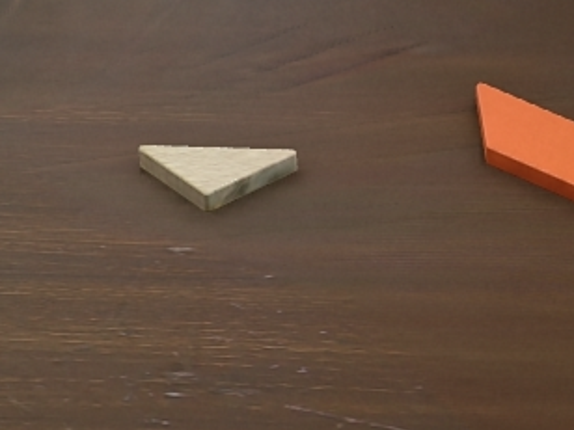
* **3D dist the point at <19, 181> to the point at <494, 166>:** 0.6 ft.
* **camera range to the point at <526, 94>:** 4.7 ft.
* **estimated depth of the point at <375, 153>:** 4.6 ft.
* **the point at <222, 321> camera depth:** 4.3 ft.
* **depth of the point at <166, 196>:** 4.5 ft.
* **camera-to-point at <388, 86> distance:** 4.7 ft.
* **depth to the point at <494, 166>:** 4.5 ft.
